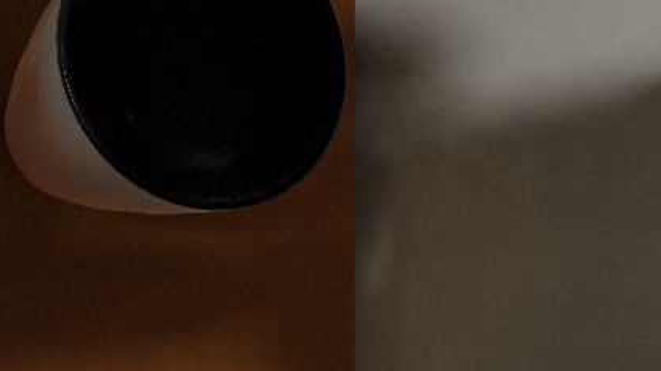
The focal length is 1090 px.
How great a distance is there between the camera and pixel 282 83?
0.360 m

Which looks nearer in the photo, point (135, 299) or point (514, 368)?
point (514, 368)

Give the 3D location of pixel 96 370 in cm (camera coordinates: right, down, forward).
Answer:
(-9.0, 7.1, 41.6)

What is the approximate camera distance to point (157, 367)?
1.407ft

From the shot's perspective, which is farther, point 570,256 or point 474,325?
point 474,325

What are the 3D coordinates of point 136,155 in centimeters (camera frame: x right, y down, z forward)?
(-7.6, -1.2, 42.7)

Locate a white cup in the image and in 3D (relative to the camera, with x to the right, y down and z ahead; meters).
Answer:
(204, 48), at (-0.045, -0.049, 0.389)

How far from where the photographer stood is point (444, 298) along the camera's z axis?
0.439 m

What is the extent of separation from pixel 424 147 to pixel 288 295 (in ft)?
0.279

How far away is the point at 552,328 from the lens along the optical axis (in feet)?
1.257

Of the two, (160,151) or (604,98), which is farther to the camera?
(160,151)

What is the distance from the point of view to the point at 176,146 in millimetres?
409

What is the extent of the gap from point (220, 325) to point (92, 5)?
145 mm

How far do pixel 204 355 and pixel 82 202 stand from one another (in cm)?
10.2

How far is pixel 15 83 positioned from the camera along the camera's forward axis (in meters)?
0.360

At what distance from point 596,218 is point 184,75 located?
6.14 inches

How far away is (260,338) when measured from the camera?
454mm

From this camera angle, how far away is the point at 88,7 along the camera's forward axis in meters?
0.372
